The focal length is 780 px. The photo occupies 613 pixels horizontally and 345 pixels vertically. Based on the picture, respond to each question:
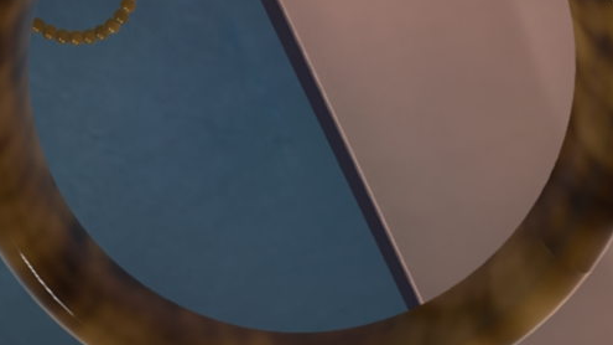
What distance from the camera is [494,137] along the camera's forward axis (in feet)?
0.41

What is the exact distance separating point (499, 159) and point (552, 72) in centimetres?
1.6

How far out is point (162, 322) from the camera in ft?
0.26

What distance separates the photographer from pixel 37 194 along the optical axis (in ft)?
0.24

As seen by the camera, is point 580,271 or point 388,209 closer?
point 580,271

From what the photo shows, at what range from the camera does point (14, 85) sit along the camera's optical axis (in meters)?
0.07

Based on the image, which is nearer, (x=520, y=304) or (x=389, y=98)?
(x=520, y=304)

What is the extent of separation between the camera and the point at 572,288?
0.244 feet

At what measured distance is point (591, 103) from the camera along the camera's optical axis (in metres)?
0.07

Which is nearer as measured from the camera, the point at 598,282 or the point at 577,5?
the point at 577,5

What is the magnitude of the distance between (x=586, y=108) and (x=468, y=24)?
0.05m

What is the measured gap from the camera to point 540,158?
126 mm

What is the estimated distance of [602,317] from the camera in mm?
136

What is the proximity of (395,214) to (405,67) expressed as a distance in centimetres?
2.4

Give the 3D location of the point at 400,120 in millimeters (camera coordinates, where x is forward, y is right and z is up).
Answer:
(122, 15, 8)

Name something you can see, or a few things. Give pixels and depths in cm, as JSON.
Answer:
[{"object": "mottled brown bangle", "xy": [471, 310], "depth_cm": 7.8}]

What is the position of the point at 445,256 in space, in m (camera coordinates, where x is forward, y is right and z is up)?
(0.130, 0.023, -0.014)
